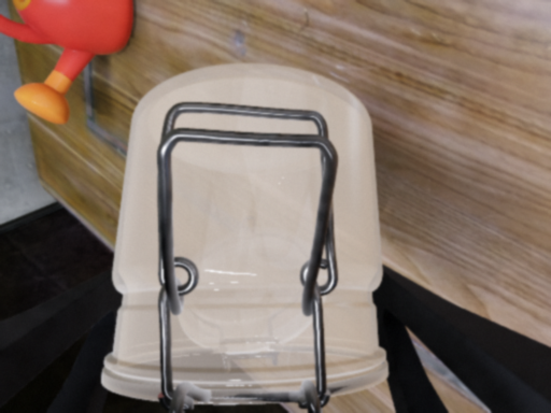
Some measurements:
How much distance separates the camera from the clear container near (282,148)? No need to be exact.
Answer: Close to 8 centimeters.
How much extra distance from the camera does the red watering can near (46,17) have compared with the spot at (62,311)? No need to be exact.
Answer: It's 29 centimeters farther away.
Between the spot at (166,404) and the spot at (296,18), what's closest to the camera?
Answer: The closer one is the spot at (166,404).
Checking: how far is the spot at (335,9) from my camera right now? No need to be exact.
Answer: It's 28 centimeters away.
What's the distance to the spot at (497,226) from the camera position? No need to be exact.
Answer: I'd estimate 27 centimeters.
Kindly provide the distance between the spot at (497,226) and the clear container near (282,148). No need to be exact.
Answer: The distance is about 26 centimeters.
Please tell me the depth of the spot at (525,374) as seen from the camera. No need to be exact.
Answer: Estimated at 5 centimeters.
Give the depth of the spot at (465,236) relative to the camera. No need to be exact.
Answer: It's 29 centimeters away.
